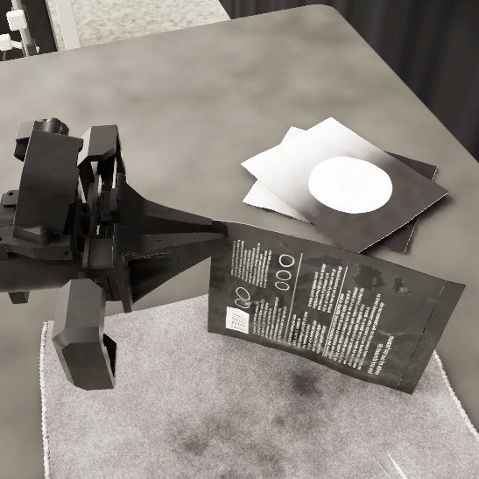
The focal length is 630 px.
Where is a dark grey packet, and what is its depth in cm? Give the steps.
Position in the image: (276, 286)
Endpoints: (210, 269), (421, 335)
Size in the image = sqrt((421 - 210)^2 + (335 - 269)^2) = 221 px
Physical size ≈ 14.7 cm
Depth = focal length * physical size / size in the image = 630 * 14.7 / 221 = 41.9 cm
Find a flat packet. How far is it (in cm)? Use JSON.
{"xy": [351, 203], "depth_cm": 59.8}
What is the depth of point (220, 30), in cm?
86.6
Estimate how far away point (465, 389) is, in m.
0.467
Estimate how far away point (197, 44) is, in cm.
84.3
